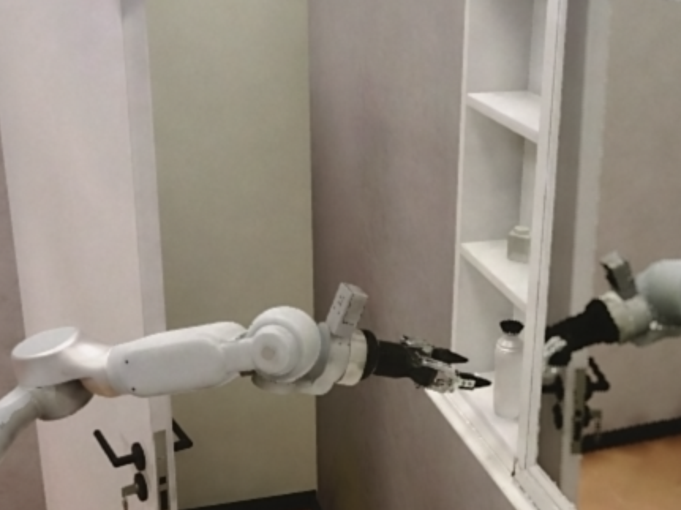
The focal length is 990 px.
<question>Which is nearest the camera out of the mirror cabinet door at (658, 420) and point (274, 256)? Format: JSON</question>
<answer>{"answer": "mirror cabinet door at (658, 420)"}</answer>
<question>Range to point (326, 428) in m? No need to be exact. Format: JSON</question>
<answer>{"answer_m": 3.1}</answer>
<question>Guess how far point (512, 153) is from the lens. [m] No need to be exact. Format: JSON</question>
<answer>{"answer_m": 1.4}</answer>
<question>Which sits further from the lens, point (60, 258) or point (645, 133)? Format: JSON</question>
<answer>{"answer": "point (60, 258)"}</answer>
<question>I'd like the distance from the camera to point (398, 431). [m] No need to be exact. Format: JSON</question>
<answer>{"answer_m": 2.3}</answer>
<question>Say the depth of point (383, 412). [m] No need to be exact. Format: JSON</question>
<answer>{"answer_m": 2.4}</answer>
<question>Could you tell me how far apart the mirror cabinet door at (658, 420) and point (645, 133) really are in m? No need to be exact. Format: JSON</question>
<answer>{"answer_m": 0.3}</answer>
